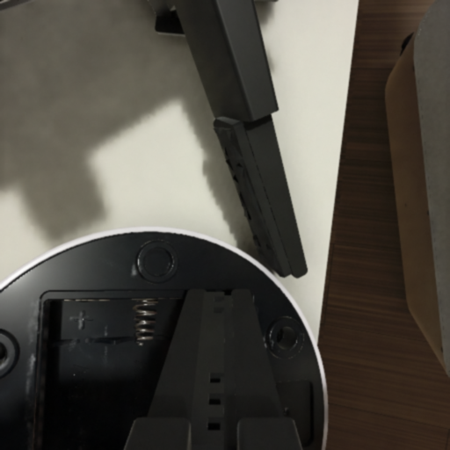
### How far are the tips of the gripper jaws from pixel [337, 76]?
7.5 centimeters

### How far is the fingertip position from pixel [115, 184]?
6.8 centimeters

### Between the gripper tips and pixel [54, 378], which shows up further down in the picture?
Pixel [54, 378]

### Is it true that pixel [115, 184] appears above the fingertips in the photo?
Yes

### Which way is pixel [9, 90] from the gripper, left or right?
Left

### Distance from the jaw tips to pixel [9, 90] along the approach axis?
7.3 centimeters

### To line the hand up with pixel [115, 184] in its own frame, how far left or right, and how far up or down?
3.5 centimeters left, 1.7 centimeters up

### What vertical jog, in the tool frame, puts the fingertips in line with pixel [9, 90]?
4.6 centimeters up

